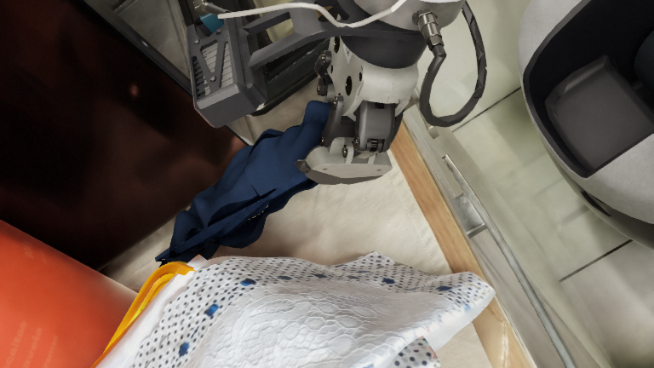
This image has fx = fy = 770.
<question>closer to camera: the point at <371, 186> or the point at <576, 296>?</question>
<answer>the point at <371, 186></answer>
<question>If I'm looking through this camera, how far away is the point at <570, 50>?</question>
<answer>53.1 in</answer>
<question>What's the additional depth of the point at <517, 83> compared with the point at <413, 13>?</question>
<answer>52.3 in</answer>
<question>What distance is there between the point at <36, 211> and the point at <517, 83>?</question>
<answer>52.3 in</answer>
<question>In this picture, how far from the camera is the point at <36, 211>?</question>
<answer>25.0 in</answer>
